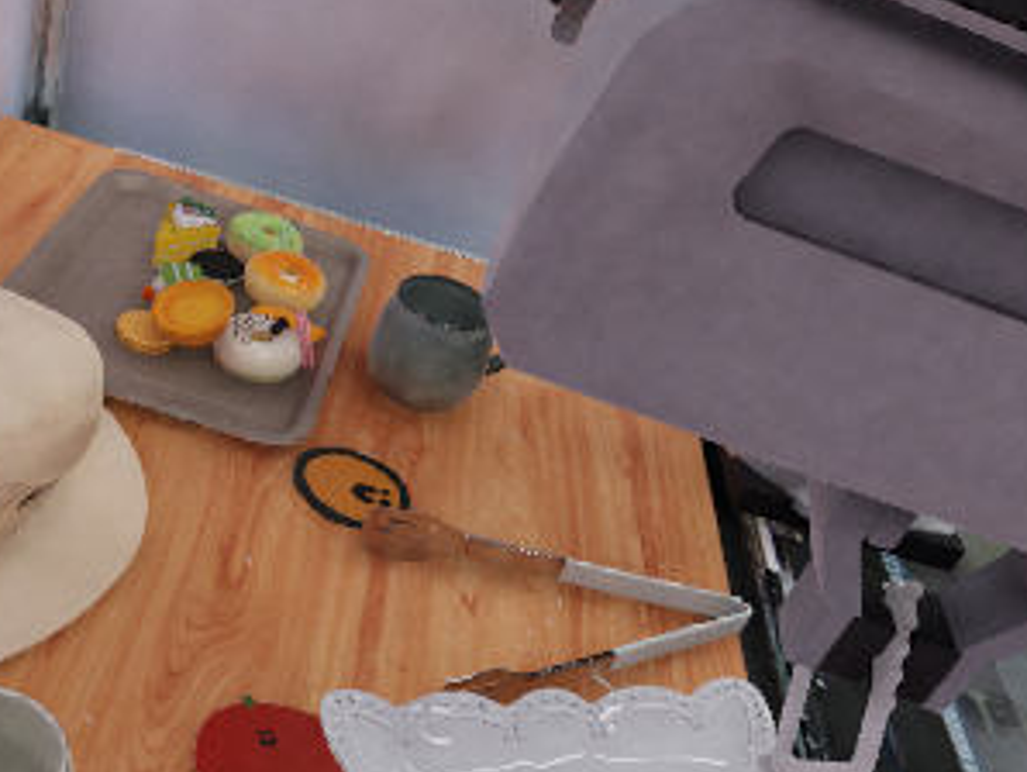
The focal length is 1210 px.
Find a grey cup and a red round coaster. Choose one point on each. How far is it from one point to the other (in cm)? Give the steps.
Grey cup: at (425, 370), depth: about 93.4 cm
Red round coaster: at (277, 749), depth: about 66.7 cm
Gap across the image: about 24.1 cm
Depth gap = 93.4 - 66.7 = 26.7 cm
Distance = sqrt(gap across the image^2 + depth gap^2) = sqrt(24.1^2 + 26.7^2) = 36.0 cm
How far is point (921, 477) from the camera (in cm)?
20.0
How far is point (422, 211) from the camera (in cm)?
129.4
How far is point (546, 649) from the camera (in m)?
0.802
